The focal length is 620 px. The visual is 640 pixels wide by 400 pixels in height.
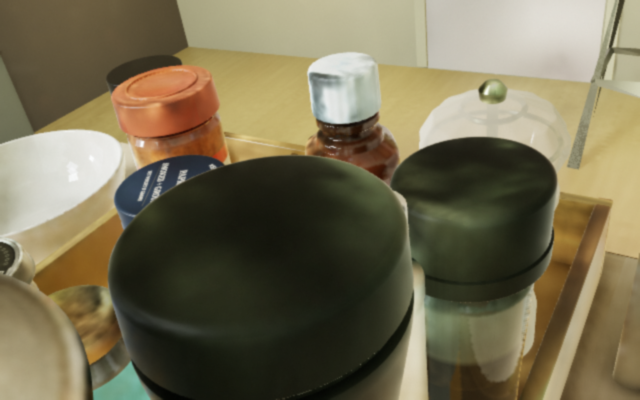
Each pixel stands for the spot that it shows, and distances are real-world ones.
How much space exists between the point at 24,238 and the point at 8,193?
12.5cm

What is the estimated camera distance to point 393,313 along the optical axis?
98 mm

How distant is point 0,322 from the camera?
0.231 ft

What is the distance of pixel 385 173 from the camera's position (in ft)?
0.846

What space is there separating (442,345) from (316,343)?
129mm

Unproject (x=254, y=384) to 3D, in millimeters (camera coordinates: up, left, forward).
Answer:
(-26, 9, 89)

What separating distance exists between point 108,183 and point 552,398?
0.952 ft

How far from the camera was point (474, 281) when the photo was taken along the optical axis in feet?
0.605

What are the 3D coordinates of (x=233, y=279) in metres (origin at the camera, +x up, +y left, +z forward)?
(-0.012, 0.013, 0.093)

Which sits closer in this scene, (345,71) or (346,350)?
(346,350)

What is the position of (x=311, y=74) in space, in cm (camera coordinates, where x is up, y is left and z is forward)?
(5.0, 0.3, 24.8)

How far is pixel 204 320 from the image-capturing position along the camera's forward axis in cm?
8.7

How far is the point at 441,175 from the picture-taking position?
0.195 m

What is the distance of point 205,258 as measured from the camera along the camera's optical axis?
0.320ft

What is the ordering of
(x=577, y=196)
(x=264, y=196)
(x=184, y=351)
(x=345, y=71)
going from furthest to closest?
(x=577, y=196) → (x=345, y=71) → (x=264, y=196) → (x=184, y=351)

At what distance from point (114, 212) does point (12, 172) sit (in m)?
0.161

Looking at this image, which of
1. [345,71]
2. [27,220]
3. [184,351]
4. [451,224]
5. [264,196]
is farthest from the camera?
[27,220]

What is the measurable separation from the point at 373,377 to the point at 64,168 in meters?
0.443

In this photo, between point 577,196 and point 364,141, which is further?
point 577,196

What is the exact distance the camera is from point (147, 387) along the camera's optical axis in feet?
0.333

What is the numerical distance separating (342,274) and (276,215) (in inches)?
0.75

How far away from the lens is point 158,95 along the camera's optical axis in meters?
0.326

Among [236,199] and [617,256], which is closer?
[236,199]
